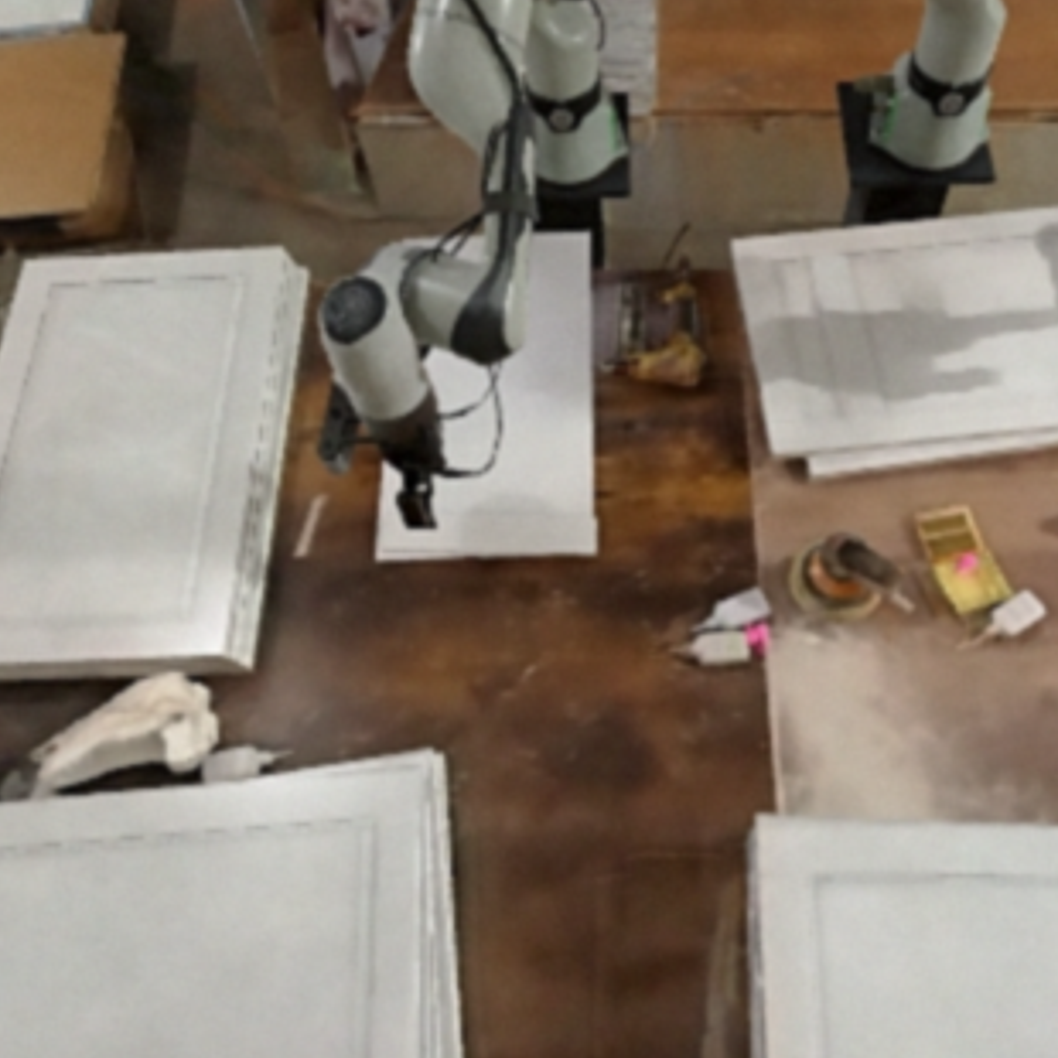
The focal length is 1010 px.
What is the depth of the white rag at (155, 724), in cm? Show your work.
Physical size ≈ 19.1 cm
Endpoints: (51, 738), (214, 717)
Size in the image = √((214 - 51)² + (738 - 717)²) = 164 px
Depth = focal length × physical size / size in the image = 1010 × 19.1 / 164 = 117.6 cm
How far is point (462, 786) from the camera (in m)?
1.229
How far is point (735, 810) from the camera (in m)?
1.204
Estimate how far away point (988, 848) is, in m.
1.081
